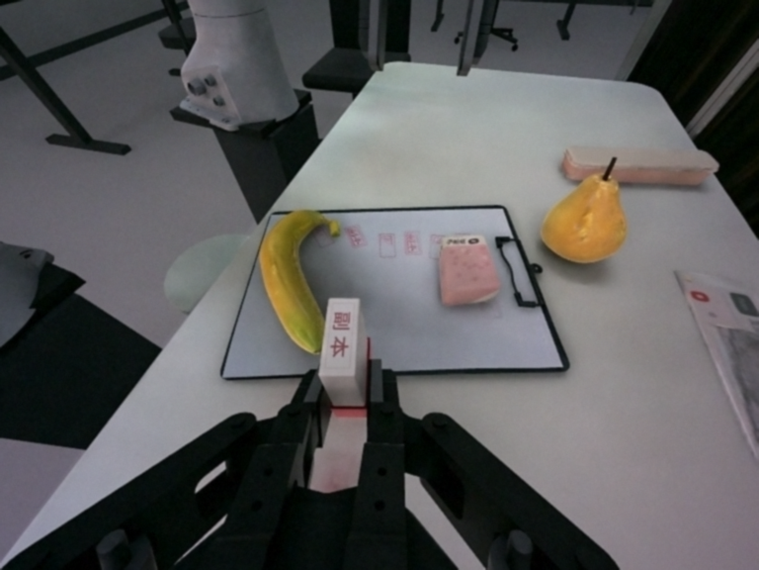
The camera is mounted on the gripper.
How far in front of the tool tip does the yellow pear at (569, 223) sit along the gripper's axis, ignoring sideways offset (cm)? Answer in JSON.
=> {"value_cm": 17.2}
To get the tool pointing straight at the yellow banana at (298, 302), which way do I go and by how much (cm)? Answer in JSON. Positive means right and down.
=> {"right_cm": -5.7, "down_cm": -0.6}
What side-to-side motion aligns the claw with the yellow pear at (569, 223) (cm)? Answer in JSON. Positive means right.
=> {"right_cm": 20.9}
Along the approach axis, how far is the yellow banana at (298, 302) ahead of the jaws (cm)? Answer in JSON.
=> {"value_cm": 11.4}
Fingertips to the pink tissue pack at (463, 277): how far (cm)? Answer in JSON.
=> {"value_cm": 17.2}
